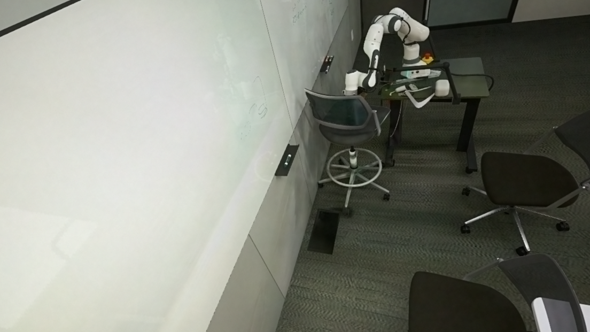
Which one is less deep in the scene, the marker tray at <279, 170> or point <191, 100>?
Point <191, 100>.
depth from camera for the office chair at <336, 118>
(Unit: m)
About 2.10 meters.
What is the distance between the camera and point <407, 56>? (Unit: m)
About 2.35 meters.
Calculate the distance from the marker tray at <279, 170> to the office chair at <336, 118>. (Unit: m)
About 0.58 meters.
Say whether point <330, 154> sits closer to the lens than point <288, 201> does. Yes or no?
No.
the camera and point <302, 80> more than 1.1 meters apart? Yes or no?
Yes.
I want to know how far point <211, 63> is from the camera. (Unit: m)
About 1.20 meters.
